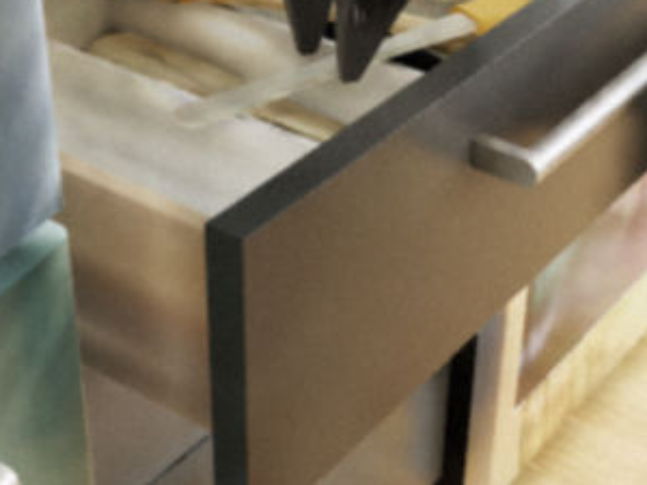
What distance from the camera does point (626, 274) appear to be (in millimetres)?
1668

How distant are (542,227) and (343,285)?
19.4 cm

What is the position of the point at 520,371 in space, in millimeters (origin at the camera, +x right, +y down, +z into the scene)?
(200, 131, 1496)

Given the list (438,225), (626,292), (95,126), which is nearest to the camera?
(438,225)

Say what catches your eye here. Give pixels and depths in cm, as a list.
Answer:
- drawer (223, 343): 57.4 cm

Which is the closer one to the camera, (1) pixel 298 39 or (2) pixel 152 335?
(2) pixel 152 335

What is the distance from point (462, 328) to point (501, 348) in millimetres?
710

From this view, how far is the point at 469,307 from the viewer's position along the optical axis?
732mm

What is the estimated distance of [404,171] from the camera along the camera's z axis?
624mm

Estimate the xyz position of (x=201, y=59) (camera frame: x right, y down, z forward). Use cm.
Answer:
(-7.2, -10.8, 87.0)

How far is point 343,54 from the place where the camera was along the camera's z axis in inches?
29.17

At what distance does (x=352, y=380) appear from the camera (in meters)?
0.654

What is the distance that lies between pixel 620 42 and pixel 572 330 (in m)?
0.841

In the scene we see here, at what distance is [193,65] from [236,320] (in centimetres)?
32.7

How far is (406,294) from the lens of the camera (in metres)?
0.668

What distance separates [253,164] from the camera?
747 mm

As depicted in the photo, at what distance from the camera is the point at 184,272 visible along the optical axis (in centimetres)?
60.6

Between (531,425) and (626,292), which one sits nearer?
(531,425)
